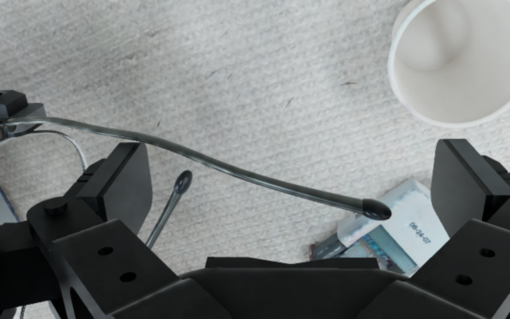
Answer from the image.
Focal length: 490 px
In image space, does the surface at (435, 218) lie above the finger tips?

No.

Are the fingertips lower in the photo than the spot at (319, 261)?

No.

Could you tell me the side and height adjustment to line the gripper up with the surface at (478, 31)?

Slide 12.1 centimeters to the right and 1.1 centimeters up.

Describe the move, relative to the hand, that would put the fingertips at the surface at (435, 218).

11.3 centimeters to the right, 12.4 centimeters down and 18.0 centimeters forward to reach the surface at (435, 218).

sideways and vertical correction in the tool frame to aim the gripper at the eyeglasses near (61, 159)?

To line the gripper up with the eyeglasses near (61, 159) in its own frame, it should move 9.5 centimeters to the left and 2.2 centimeters down.

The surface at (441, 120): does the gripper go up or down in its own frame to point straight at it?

For pointing at the surface at (441, 120), the required vertical shift in gripper coordinates is down.

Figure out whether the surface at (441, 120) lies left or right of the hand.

The answer is right.

